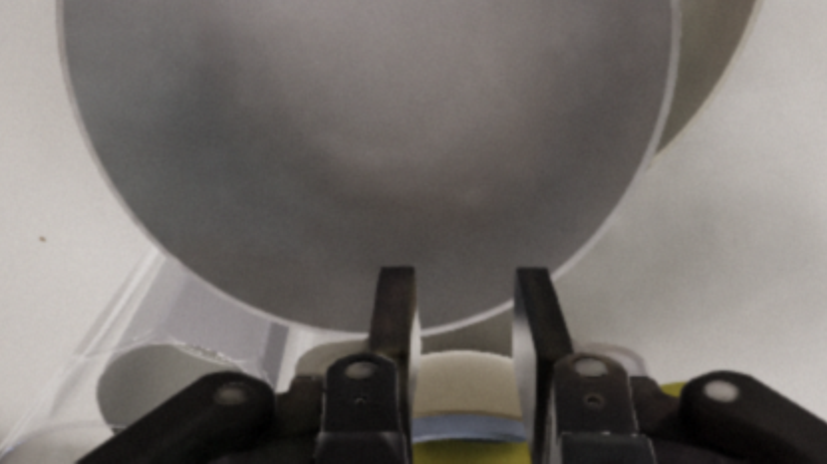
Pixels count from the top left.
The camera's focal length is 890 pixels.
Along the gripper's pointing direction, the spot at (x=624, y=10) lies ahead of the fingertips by 10.4 cm.
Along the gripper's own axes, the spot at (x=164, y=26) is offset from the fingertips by 9.5 cm left, 3.9 cm up and 12.6 cm forward.
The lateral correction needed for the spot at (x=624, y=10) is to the right.
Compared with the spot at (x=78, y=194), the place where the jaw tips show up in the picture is lower.
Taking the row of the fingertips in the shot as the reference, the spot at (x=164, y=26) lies above it.
